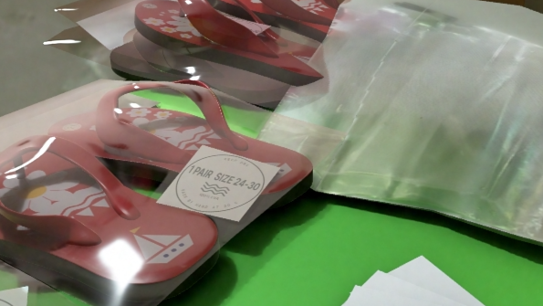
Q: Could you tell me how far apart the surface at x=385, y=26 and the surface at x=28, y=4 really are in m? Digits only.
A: 0.620
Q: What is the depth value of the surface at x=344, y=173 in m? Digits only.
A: 0.357
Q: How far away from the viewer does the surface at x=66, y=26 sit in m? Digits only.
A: 0.987
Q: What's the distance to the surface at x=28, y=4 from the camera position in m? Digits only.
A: 0.924
